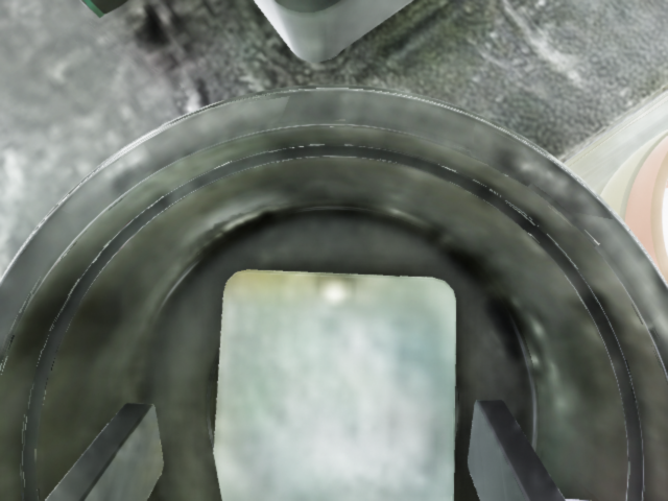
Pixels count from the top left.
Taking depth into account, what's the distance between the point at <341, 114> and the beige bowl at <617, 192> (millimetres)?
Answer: 200 millimeters
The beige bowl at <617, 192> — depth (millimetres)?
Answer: 215 millimeters
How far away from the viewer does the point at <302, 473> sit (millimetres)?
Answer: 110 millimeters
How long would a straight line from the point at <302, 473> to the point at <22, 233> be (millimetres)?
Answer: 129 millimeters
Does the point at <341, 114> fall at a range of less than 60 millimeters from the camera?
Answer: no
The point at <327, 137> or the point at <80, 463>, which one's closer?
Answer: the point at <80, 463>
